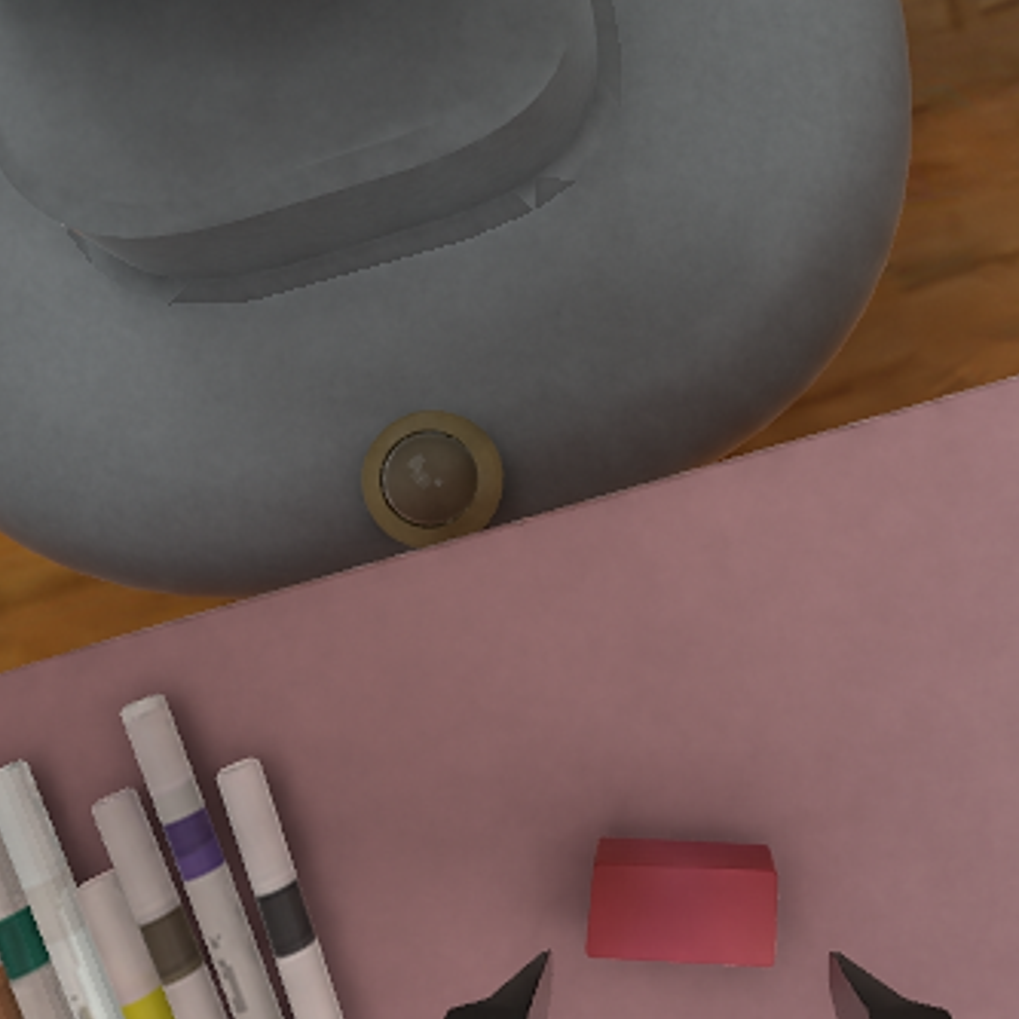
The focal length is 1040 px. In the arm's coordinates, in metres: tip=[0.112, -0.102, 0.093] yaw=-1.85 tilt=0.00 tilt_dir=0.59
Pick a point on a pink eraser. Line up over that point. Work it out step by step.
Pink eraser: at (723, 882)
Spot straight below the gripper: (686, 906)
Gap right in the picture ≈ 0.008 m
Gap up in the picture ≈ 0.005 m
Picture right, in the arm's axes = (cos(yaw), sin(yaw)) = (cos(-1.85), sin(-1.85)) = (-0.276, -0.961)
Picture up, in the arm's axes = (-sin(yaw), cos(yaw)) = (0.961, -0.276)
Move = gap right * picture right + gap up * picture up = 0.008 * (-0.276, -0.961) + 0.005 * (0.961, -0.276) = (0.003, -0.009) m
Target = tip + move = (0.112, -0.102) + (0.003, -0.009) = (0.115, -0.111) m
Length of the move = sqrt(0.003^2 + (-0.009)^2) = 0.009 m
Lined up to begin with (within 0.02 m)? 0.009 < 0.02, so yes
